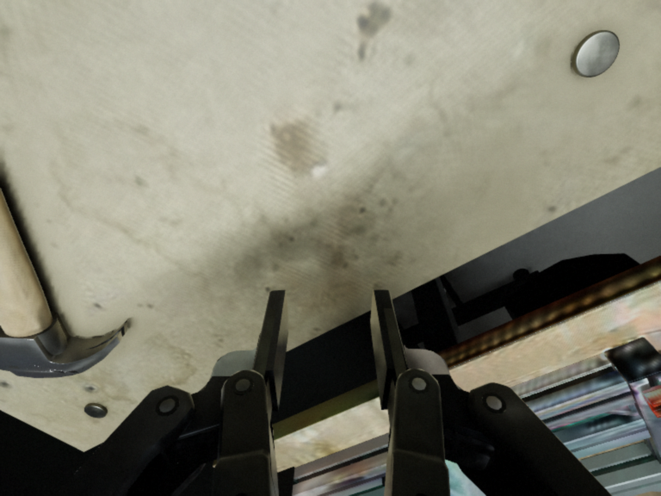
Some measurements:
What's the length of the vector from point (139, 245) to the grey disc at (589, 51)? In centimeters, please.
21.2 cm.

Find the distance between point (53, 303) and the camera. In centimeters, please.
20.4 cm.

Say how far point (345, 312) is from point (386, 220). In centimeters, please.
6.3 cm.

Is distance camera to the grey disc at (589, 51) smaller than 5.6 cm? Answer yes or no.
No.

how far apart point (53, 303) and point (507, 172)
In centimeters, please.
25.1 cm.

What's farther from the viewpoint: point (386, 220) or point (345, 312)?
Point (345, 312).

